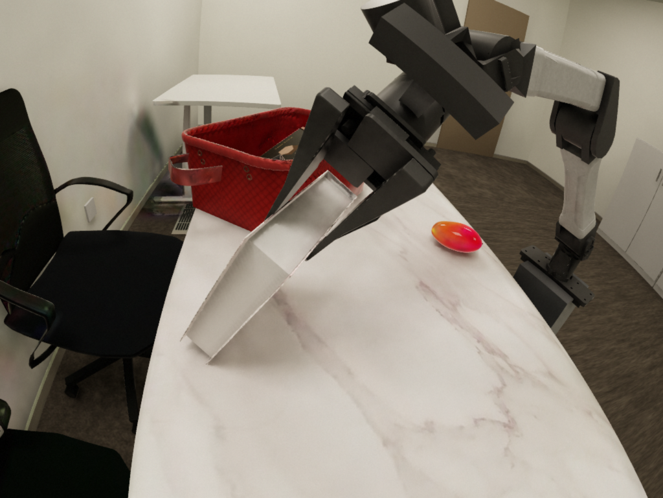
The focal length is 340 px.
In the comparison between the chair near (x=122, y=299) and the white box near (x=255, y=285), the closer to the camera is the white box.
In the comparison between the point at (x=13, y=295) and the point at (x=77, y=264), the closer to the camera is the point at (x=13, y=295).
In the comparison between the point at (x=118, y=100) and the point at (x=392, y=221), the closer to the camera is the point at (x=392, y=221).
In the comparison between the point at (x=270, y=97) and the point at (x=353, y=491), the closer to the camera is the point at (x=353, y=491).
